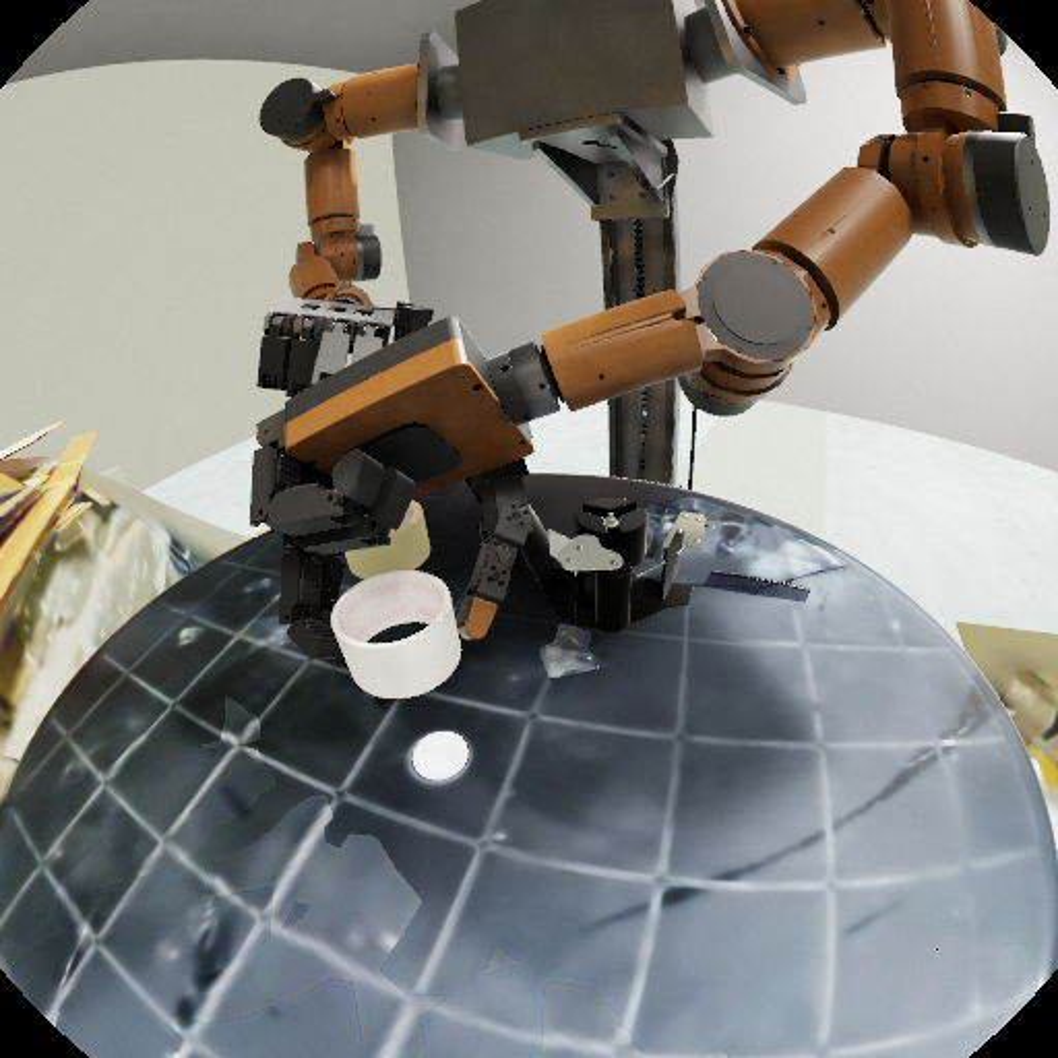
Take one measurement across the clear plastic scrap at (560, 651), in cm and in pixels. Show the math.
Physical span ≈ 3.9 cm
Edges: (539, 656), (588, 645)
Apparent span = √((588 - 539)² + (656 - 645)²) = 50 px
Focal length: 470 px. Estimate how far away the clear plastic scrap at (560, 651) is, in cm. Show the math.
Depth = focal length · physical span / apparent span = 470 · 3.9 / 50 = 36.7 cm
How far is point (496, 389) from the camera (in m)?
0.255
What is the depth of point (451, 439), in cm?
28.1
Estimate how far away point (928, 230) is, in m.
0.236
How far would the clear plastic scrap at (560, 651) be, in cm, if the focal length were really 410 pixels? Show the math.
Depth = focal length · physical span / apparent span = 410 · 3.9 / 50 = 32.0 cm
